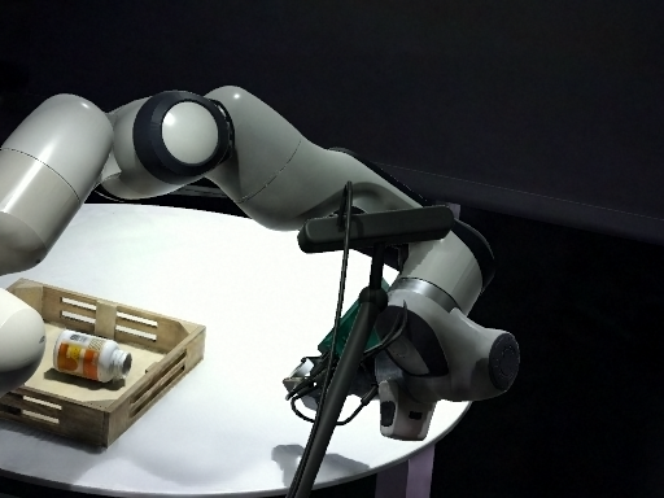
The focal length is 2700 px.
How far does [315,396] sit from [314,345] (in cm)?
41.3

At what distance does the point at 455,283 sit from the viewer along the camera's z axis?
3.167 meters

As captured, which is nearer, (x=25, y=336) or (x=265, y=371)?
(x=25, y=336)

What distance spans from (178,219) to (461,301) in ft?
3.274

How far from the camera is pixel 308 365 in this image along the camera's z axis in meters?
3.402

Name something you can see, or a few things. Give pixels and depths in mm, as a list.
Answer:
- white bottle (87, 352): 3527 mm

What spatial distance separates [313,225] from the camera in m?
2.907

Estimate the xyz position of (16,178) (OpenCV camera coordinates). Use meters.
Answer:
(-0.340, -0.076, 2.902)

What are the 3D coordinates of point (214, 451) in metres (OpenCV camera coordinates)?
(-0.148, 0.256, 3.409)

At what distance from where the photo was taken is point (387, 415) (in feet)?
10.683

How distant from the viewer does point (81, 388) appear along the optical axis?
11.575 feet

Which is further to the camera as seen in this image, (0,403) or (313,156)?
(0,403)

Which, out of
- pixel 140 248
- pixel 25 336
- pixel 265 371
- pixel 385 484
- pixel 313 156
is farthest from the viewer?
pixel 385 484

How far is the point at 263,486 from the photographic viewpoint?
3337 millimetres

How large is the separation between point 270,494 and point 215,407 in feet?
0.729

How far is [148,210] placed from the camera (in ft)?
13.465

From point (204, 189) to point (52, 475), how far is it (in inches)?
15.86

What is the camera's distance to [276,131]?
120.62 inches
